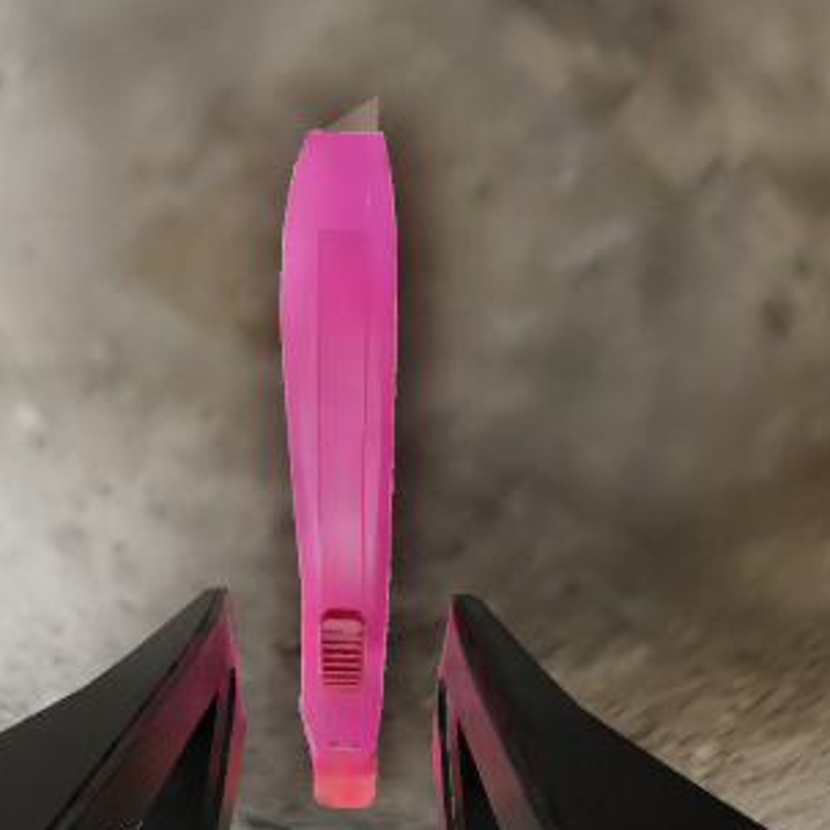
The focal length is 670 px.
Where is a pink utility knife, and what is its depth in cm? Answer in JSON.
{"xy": [341, 532], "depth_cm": 9.9}
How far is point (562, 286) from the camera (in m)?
0.091
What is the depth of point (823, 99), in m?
0.080
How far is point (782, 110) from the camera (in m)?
0.081
